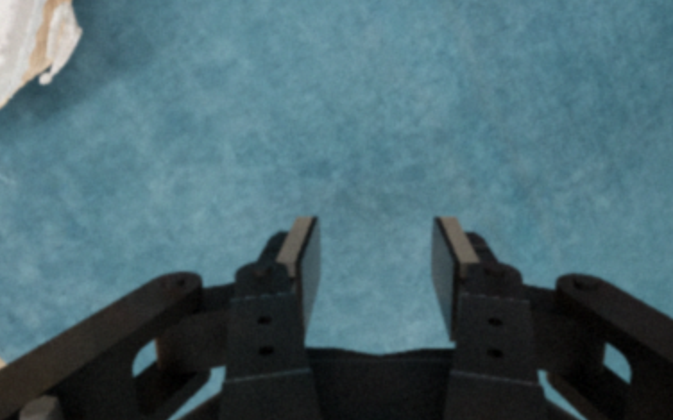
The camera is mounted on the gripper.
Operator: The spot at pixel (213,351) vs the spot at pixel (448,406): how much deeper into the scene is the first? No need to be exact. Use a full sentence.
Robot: Taking the spot at pixel (448,406) as the reference, the spot at pixel (213,351) is farther away by 5 cm.
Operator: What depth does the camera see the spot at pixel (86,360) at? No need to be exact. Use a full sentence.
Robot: Measured from the camera, the spot at pixel (86,360) is 9 cm away.
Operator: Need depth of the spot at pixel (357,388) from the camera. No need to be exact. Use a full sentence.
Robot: The picture puts the spot at pixel (357,388) at a depth of 8 cm.
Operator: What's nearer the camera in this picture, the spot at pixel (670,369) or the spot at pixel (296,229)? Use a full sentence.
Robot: For the spot at pixel (670,369) versus the spot at pixel (296,229), closer to the camera is the spot at pixel (670,369).
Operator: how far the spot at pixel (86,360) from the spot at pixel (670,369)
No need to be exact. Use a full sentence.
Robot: A string stretched from the spot at pixel (86,360) to the spot at pixel (670,369) would measure 10 cm.
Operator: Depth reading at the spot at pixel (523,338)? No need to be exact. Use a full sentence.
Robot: From where the picture was taken, the spot at pixel (523,338) is about 8 cm away.
